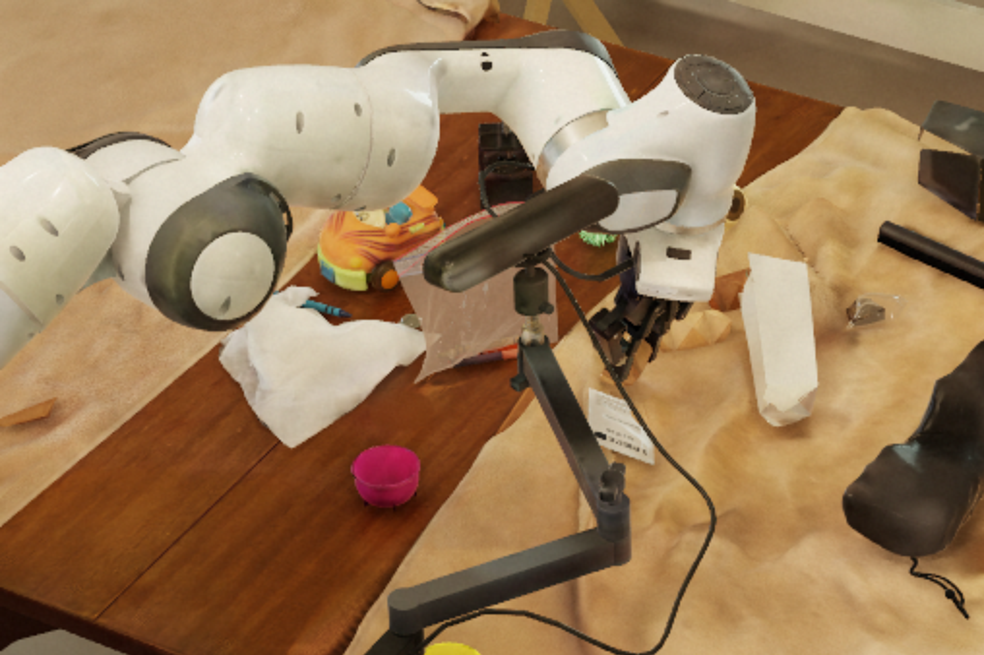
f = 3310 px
### Set the gripper width for the white box near (779, 283): how wide is it (centimeters)? Round it.
About 6 cm across.

### Roughly how far is the black rod near (950, 260) from the white box near (779, 283) in the actual scene (centimeters)? Round it.
Around 21 cm, point to point.

### the depth at the black pouch near (915, 504) (centimeters)? Round it.
The camera is 277 cm from the black pouch near (915, 504).

